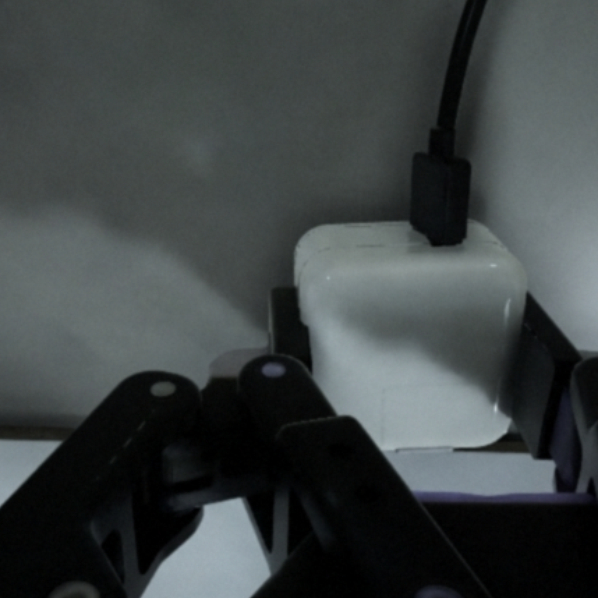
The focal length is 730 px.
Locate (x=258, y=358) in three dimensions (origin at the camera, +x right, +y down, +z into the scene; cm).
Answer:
(-0.7, 1.0, 12.7)

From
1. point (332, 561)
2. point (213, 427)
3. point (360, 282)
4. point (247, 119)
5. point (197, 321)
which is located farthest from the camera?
point (197, 321)

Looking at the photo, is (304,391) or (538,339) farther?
(538,339)

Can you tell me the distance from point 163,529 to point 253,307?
0.073m

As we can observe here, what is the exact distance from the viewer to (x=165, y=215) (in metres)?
0.172

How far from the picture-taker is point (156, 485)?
11.9 centimetres

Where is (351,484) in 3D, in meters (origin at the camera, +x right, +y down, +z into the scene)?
(0.006, 0.023, 0.090)

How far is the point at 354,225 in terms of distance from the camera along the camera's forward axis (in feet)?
0.526

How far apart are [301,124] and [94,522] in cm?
10.2

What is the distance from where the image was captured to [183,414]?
0.113 meters

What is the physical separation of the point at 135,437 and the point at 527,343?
80 mm

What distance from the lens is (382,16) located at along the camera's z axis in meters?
0.153

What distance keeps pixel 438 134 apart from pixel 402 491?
0.257 ft

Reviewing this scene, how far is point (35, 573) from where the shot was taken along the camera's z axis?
8.1 cm

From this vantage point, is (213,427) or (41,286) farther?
(41,286)

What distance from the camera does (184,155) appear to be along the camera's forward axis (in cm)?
16.6

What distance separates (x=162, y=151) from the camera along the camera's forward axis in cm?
16.5
